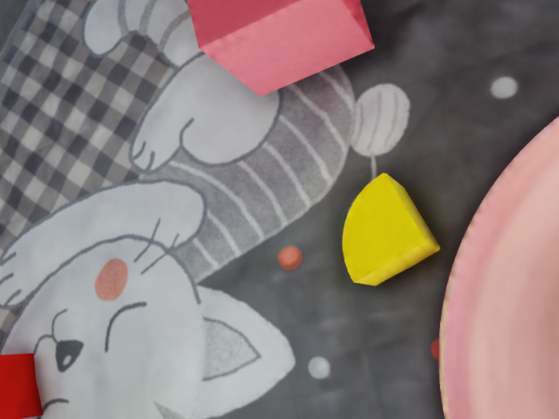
Which lies at the greater depth: the yellow quarter round block located at (383, 246) or the spot at pixel (97, 62)?
spot at pixel (97, 62)

Which object lies further away from the lens, the spot at pixel (198, 390) or the spot at pixel (557, 107)?
spot at pixel (198, 390)

is the spot at pixel (140, 251) closer than 40 cm to the camera
Yes.

How far is the spot at pixel (34, 385) from where the picture was taken? Give it in cm. Just the number.
30.2

Give the 3D distance separating the yellow quarter round block located at (383, 246) and the spot at pixel (97, 62). Give it in cm. Just the number.
18.5

Work out how far the spot at pixel (222, 305) is from the camera's viewpoint. Give it in cm. Just the number.
27.0

How far away does the spot at pixel (41, 393) sit from the point where this was shot? Give it in cm. Just the number.
30.2

